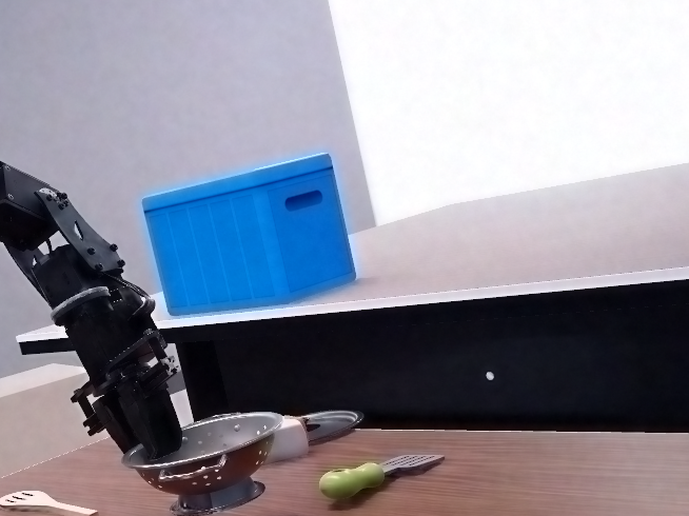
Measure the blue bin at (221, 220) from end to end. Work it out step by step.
True span ≈ 17.9 cm
Endpoints: (155, 264), (344, 218)
Apparent span = √((344 − 155)² + (264 − 218)²) = 195 px
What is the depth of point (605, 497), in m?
0.637
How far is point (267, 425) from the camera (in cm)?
72.7
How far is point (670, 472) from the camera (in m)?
0.652
